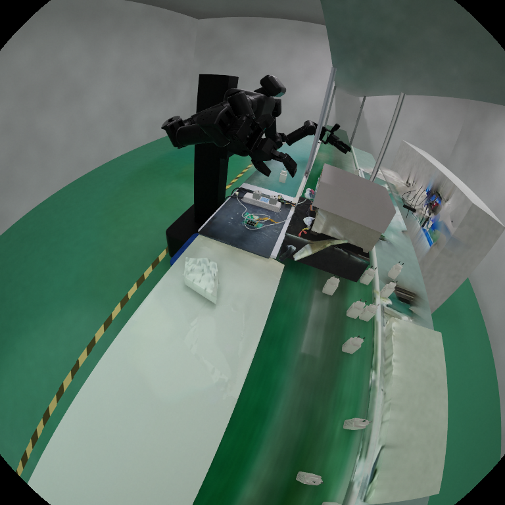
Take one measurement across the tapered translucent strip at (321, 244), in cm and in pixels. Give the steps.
Real span ≈ 16.8 cm
Opposite edges: (293, 255), (337, 239)
Apparent span = √((337 - 293)² + (255 - 239)²) = 47 px
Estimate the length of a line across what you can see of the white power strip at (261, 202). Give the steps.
Real span ≈ 18.0 cm
Opposite edges: (243, 197), (279, 207)
Apparent span = √((279 - 243)² + (207 - 197)²) = 37 px
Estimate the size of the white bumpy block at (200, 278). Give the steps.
Real span ≈ 10.9 cm
Opposite edges: (183, 276), (218, 282)
Apparent span = √((218 - 183)² + (282 - 276)²) = 36 px
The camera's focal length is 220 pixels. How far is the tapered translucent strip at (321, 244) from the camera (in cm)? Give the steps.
Depth = focal length · real span / apparent span = 220 · 16.8 / 47 = 78.6 cm
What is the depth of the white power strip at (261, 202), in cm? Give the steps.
Depth = focal length · real span / apparent span = 220 · 18.0 / 37 = 107.0 cm
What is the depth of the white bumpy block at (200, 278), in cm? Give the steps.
Depth = focal length · real span / apparent span = 220 · 10.9 / 36 = 66.6 cm
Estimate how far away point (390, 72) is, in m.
0.536
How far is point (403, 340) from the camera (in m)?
0.568
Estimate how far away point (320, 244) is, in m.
0.743
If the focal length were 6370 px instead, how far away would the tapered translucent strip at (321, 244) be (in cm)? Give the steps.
Depth = focal length · real span / apparent span = 6370 · 16.8 / 47 = 2276.9 cm
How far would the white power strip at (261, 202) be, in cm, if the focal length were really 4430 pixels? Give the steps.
Depth = focal length · real span / apparent span = 4430 · 18.0 / 37 = 2155.1 cm
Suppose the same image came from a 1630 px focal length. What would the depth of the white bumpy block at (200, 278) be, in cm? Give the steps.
Depth = focal length · real span / apparent span = 1630 · 10.9 / 36 = 493.5 cm
